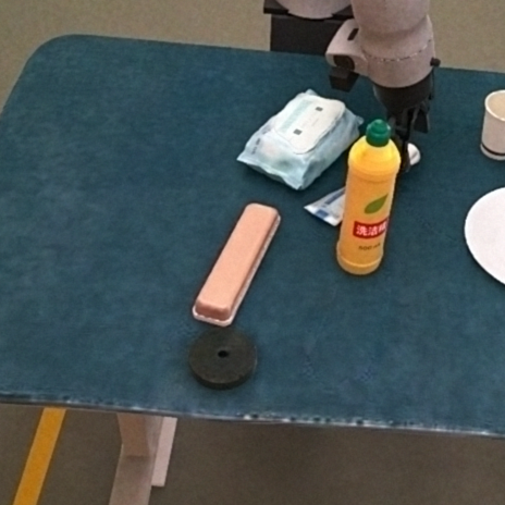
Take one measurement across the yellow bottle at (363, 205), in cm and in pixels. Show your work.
True size ≈ 5.6 cm
Edges: (345, 203), (389, 209)
Size in the image = √((389 − 345)² + (209 − 203)²) = 44 px
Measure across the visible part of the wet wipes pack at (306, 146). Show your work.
True size ≈ 10.6 cm
Edges: (276, 114), (326, 167)
Size in the image = √((326 − 276)² + (167 − 114)²) = 73 px
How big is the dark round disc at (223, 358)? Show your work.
True size ≈ 8.0 cm
Edges: (188, 358), (256, 358)
Size in the image = 256 − 188 = 68 px
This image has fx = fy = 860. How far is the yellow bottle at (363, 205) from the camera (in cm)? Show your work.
Distance = focal length × true size ÷ size in the image = 860 × 5.6 ÷ 44 = 109.5 cm
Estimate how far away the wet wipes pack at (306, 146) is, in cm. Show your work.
Distance = focal length × true size ÷ size in the image = 860 × 10.6 ÷ 73 = 124.9 cm
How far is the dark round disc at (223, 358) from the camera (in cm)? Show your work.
Distance = focal length × true size ÷ size in the image = 860 × 8.0 ÷ 68 = 101.2 cm
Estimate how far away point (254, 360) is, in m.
1.017
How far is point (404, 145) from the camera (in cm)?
112.7
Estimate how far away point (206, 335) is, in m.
1.035
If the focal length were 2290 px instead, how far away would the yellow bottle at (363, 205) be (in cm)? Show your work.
Distance = focal length × true size ÷ size in the image = 2290 × 5.6 ÷ 44 = 291.5 cm
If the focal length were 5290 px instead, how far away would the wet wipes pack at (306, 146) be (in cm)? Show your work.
Distance = focal length × true size ÷ size in the image = 5290 × 10.6 ÷ 73 = 768.1 cm
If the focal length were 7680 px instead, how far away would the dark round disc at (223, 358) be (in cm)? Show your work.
Distance = focal length × true size ÷ size in the image = 7680 × 8.0 ÷ 68 = 903.5 cm
